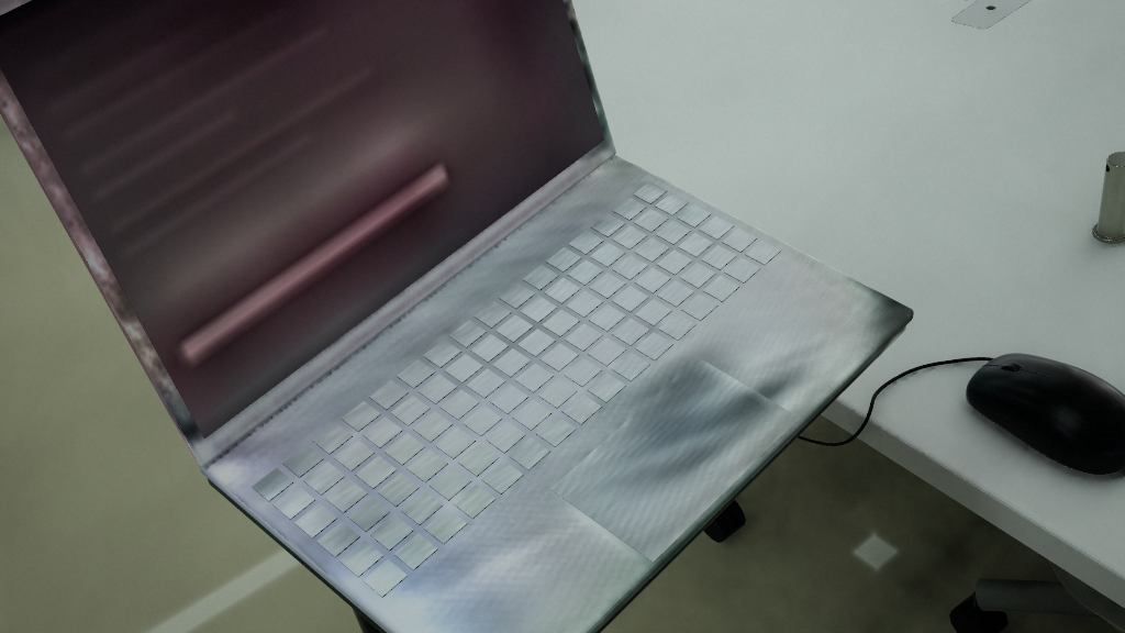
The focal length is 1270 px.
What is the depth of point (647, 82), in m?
1.213
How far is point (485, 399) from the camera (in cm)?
63.8
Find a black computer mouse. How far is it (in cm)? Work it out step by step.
Pixel: (1040, 392)
Endpoints: (1034, 449), (1075, 367)
Apparent size = √((1075 - 1034)² + (449 - 367)²) = 92 px
Actual size ≈ 5.9 cm
Depth = focal length × actual size / apparent size = 1270 × 5.9 / 92 = 81.4 cm
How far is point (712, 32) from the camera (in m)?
1.270
